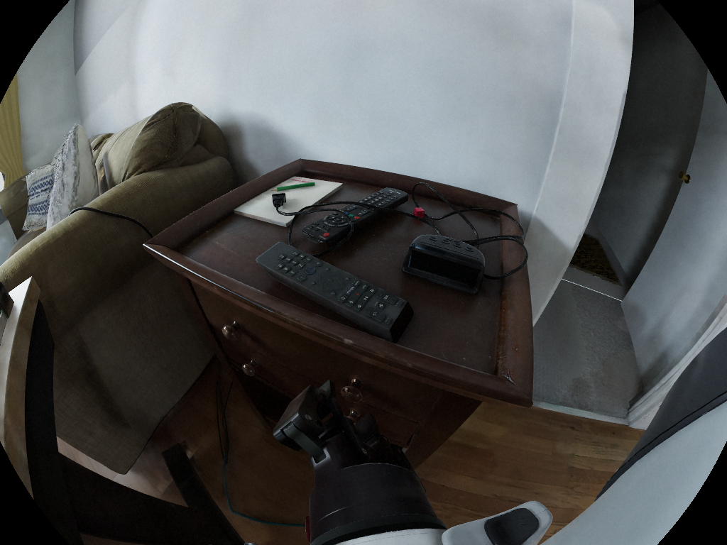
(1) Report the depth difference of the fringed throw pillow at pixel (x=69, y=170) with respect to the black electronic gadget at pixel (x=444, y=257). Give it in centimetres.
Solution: 8
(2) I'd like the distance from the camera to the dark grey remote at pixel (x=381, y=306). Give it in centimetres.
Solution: 26
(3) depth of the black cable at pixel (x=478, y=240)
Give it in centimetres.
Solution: 35
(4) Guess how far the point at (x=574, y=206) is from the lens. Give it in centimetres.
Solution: 44
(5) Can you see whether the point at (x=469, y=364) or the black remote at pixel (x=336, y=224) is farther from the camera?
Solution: black remote at pixel (x=336, y=224)
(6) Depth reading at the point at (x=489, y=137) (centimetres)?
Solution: 46
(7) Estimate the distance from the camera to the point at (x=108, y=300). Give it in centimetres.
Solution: 45
